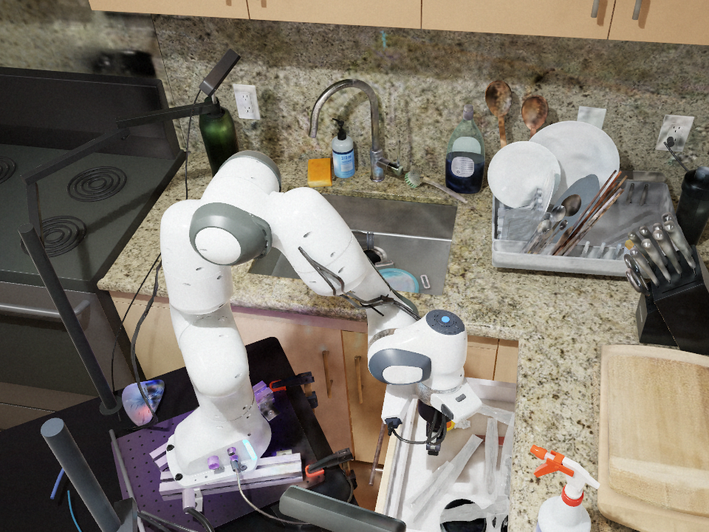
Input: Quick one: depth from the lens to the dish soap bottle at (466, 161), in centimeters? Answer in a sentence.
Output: Seen from the camera, the dish soap bottle at (466, 161) lies at a depth of 194 centimetres.
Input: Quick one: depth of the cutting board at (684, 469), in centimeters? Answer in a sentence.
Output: Seen from the camera, the cutting board at (684, 469) lies at a depth of 130 centimetres.
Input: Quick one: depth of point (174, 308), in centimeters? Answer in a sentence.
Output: Seen from the camera, point (174, 308) lies at a depth of 123 centimetres.
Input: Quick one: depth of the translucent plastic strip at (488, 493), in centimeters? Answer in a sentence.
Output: Seen from the camera, the translucent plastic strip at (488, 493) lies at a depth of 146 centimetres.
